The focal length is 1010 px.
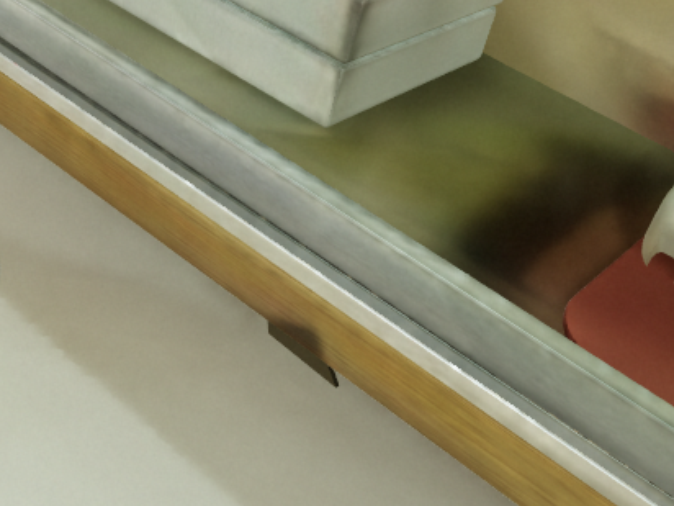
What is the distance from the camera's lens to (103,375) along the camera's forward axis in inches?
17.70

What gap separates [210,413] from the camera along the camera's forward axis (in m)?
0.446

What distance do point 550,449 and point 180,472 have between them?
0.551 ft

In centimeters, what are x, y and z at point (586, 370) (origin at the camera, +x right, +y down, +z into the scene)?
(7.6, 3.6, 31.2)

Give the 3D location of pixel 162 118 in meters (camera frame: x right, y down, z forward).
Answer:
(-0.068, -0.052, 0.390)

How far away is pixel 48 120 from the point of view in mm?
416

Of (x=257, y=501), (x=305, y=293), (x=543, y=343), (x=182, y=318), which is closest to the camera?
(x=543, y=343)

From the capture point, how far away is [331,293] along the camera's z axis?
35.2cm

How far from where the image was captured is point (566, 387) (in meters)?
0.317

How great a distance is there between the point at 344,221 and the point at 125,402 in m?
0.152

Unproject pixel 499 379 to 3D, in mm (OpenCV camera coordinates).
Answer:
(54, 42, 338)

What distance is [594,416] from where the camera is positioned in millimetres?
315

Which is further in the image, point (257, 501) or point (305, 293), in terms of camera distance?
point (257, 501)

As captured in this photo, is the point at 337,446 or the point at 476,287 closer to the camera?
the point at 476,287

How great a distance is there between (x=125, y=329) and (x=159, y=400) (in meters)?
0.046

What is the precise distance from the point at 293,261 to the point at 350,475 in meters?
0.124

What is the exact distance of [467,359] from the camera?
1.127 ft

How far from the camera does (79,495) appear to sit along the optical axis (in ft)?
1.306

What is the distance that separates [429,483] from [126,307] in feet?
0.545

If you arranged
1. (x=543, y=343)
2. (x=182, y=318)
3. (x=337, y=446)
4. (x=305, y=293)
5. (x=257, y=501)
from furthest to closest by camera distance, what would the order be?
(x=182, y=318)
(x=337, y=446)
(x=257, y=501)
(x=305, y=293)
(x=543, y=343)

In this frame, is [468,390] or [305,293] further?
[305,293]

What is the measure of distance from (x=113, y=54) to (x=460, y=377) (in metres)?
0.191

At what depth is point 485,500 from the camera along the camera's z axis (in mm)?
442
